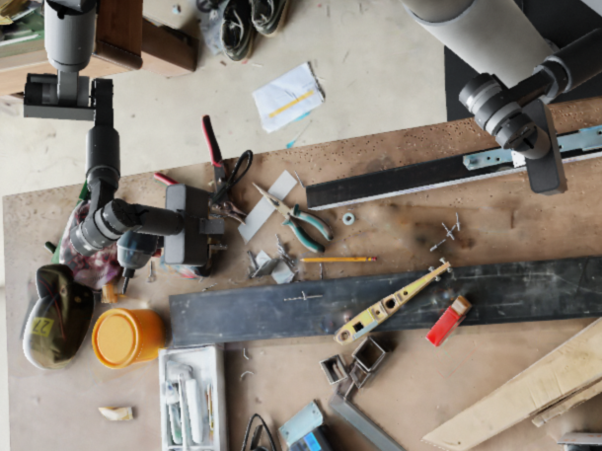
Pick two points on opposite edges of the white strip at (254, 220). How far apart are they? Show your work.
True span ≈ 9.6 cm
Edge pixels: (241, 236), (269, 202)
Span in the image = √((269 − 241)² + (236 − 202)²) = 44 px
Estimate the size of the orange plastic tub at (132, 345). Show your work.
True span ≈ 15.3 cm
Edge pixels: (91, 338), (165, 338)
Span in the image = 165 − 91 = 74 px
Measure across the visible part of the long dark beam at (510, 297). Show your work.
True span ≈ 10.4 cm
Edge pixels: (508, 262), (512, 322)
Span in the image = √((512 − 508)² + (322 − 262)²) = 60 px
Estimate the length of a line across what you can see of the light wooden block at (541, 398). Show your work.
True span ≈ 9.3 cm
Edge pixels: (525, 369), (553, 419)
Span in the image = √((553 − 525)² + (419 − 369)²) = 57 px
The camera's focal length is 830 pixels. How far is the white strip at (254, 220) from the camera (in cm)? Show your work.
Distance = focal length × true span / span in the image = 830 × 9.6 / 44 = 181.1 cm
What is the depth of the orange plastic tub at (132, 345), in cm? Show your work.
Distance = focal length × true span / span in the image = 830 × 15.3 / 74 = 171.6 cm
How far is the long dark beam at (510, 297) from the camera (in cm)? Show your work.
Distance = focal length × true span / span in the image = 830 × 10.4 / 60 = 143.9 cm
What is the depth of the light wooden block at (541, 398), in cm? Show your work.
Distance = focal length × true span / span in the image = 830 × 9.3 / 57 = 135.4 cm
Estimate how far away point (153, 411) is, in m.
1.789
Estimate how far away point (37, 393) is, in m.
1.930
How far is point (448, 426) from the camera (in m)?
1.460
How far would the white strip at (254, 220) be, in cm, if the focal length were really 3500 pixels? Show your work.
Distance = focal length × true span / span in the image = 3500 × 9.6 / 44 = 763.6 cm
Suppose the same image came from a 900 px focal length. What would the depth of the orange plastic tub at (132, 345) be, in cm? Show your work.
Distance = focal length × true span / span in the image = 900 × 15.3 / 74 = 186.1 cm
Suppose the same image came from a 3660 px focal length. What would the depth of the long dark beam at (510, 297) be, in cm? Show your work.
Distance = focal length × true span / span in the image = 3660 × 10.4 / 60 = 634.4 cm
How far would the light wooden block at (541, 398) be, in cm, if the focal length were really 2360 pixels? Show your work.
Distance = focal length × true span / span in the image = 2360 × 9.3 / 57 = 385.1 cm
